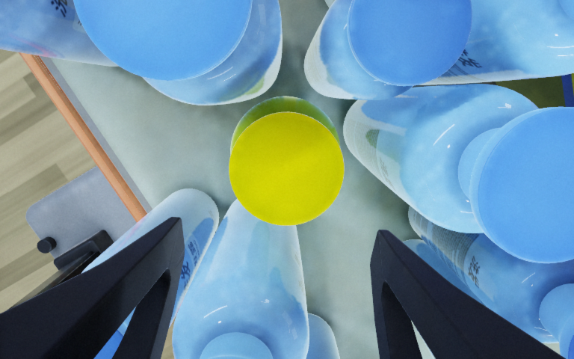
(1) hmm, the point at column 237, row 108... left of my hand or right? Answer in a sentence.
Solution: Pretty sure it's left.
(2) hmm, the point at column 222, row 139... left of my hand or right? Answer in a sentence.
Solution: Pretty sure it's left.
(3) Is the point at column 261, row 201 inside 54 mm of the manipulator's finger tips? True or false?
Solution: True
